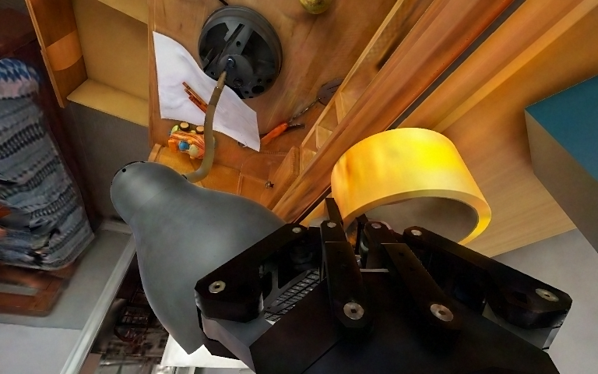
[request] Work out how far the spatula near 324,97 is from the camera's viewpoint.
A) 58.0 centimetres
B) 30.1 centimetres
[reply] A
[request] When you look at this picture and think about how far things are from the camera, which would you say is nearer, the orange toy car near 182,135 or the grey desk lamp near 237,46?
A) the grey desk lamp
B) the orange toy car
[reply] A
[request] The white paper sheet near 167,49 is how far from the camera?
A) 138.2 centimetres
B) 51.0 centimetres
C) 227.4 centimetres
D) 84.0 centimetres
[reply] B
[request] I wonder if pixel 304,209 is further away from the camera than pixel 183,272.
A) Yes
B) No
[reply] A
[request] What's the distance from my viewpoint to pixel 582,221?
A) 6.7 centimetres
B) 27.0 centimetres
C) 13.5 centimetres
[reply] C
